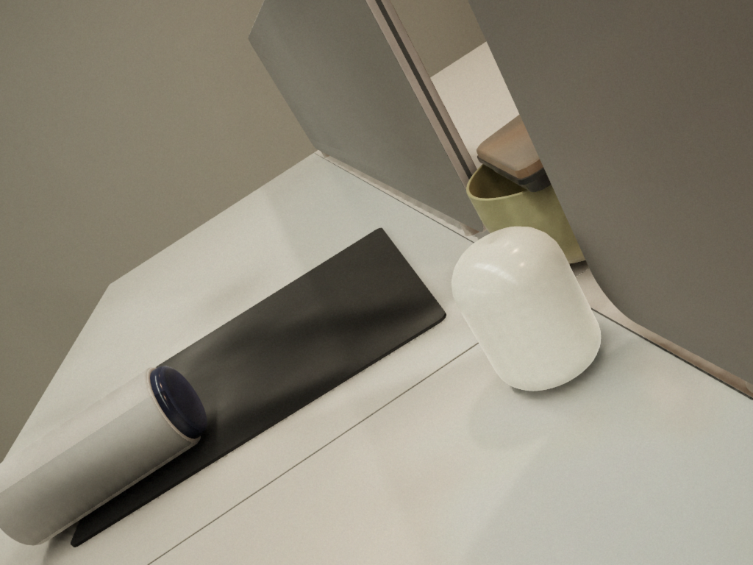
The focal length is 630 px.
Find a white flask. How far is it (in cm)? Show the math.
Position in the image: (86, 440)
Edge pixels: (70, 417), (119, 493)
Apparent size = √((119 − 70)² + (493 − 417)²) = 90 px
Actual size ≈ 8.3 cm
Depth = focal length × actual size / apparent size = 630 × 8.3 / 90 = 58.1 cm
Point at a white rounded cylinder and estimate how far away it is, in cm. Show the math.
Position in the image: (512, 292)
Edge pixels: (488, 234), (562, 383)
Apparent size = √((562 − 488)² + (383 − 234)²) = 166 px
Actual size ≈ 10.3 cm
Depth = focal length × actual size / apparent size = 630 × 10.3 / 166 = 39.1 cm
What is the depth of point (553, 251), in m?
0.376
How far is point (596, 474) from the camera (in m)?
0.329
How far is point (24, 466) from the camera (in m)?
0.562
